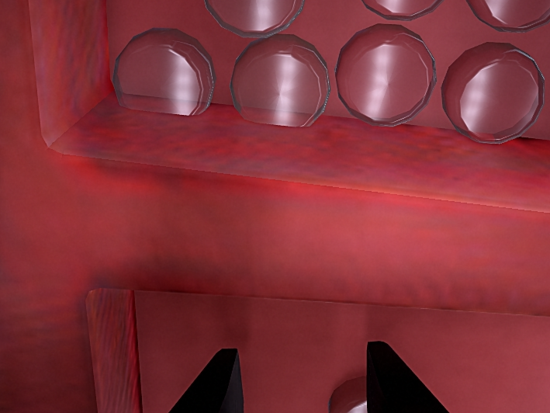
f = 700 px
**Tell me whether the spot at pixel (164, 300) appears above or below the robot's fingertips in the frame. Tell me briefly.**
In the frame, the spot at pixel (164, 300) is above the robot's fingertips.

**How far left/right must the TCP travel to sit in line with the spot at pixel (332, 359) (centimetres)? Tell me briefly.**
Maybe 0.5 cm to the right.

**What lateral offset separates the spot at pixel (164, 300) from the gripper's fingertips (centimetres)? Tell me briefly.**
For the spot at pixel (164, 300): 2.4 cm to the left.

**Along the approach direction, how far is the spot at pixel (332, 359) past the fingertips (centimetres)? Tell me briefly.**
Still 0.9 cm.

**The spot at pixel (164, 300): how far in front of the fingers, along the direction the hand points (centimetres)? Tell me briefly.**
The spot at pixel (164, 300): 1.0 cm.

